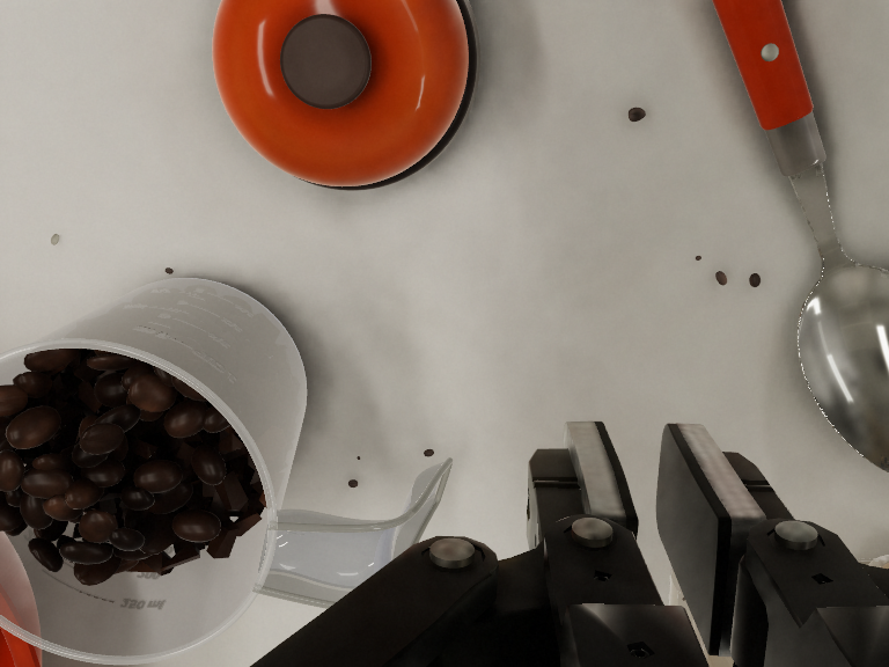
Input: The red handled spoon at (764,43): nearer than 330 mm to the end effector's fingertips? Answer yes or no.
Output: yes
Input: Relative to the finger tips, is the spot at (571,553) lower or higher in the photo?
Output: lower
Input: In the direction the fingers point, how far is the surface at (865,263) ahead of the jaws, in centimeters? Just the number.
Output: 11.5
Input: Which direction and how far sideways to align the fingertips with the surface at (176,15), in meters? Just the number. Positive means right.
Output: -0.108
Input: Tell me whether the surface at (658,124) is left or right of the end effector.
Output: right
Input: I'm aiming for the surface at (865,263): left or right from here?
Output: right
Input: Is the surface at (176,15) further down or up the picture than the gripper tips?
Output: up
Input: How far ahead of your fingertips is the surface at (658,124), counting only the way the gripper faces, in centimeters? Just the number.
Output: 11.7
